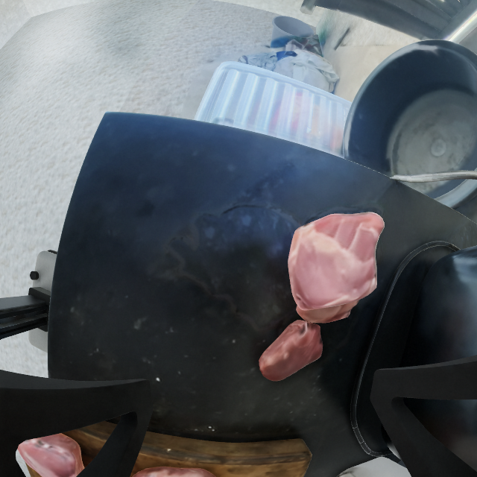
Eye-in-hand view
- Which direction along the image's vertical axis must the gripper shift to point at the thick meat chunk?
= up
- How far ahead of your fingertips is the long thin cable at 444,177, counting only the way the gripper faces? [meters] Number only.
= 0.057
- Find the offset of point 182,457 from the fingertip point, expressed in the gripper frame. [meters] Number only. Count left and up and forward as positive.
= [0.055, -0.111, 0.069]
- To point my fingers straight at the long thin cable at 444,177, up or down in my image?
= up
- Looking at this wrist-camera photo, should the end effector go up or down to be pointed right at point 198,465?
= down
- What translation, sideways and vertical only, points the jaws at point 340,252? [meters] Number only. Positive means left and up.
= [-0.056, 0.057]
- What is the distance between the camera and the thick meat chunk? [meters] Number only.
= 0.131
- With 0.037 m more along my pointing direction, would I still be short of point 340,252?
= yes
